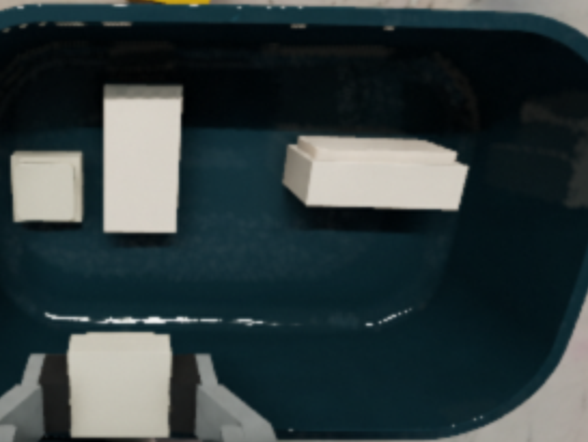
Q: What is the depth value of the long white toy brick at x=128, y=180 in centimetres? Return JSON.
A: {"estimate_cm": 19.0}
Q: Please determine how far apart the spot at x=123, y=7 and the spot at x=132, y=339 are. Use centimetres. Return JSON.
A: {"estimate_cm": 10.4}
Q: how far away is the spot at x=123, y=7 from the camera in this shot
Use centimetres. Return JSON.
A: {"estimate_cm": 13.1}
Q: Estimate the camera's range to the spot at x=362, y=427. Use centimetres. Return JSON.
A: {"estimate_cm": 22.3}
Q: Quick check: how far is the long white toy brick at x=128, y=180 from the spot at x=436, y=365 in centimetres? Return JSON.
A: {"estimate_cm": 16.4}
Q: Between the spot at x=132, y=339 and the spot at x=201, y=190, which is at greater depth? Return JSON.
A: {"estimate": "spot at x=201, y=190"}
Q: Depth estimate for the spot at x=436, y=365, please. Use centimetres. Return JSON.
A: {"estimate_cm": 26.1}
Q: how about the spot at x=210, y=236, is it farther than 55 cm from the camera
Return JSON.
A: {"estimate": false}
